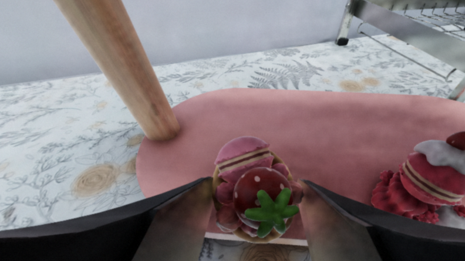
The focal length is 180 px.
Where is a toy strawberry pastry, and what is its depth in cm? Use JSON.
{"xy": [265, 195], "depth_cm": 6.8}
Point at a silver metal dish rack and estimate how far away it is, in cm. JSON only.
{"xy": [360, 7], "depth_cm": 35.8}
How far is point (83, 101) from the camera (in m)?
0.270
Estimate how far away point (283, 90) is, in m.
0.237
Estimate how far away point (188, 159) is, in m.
0.162
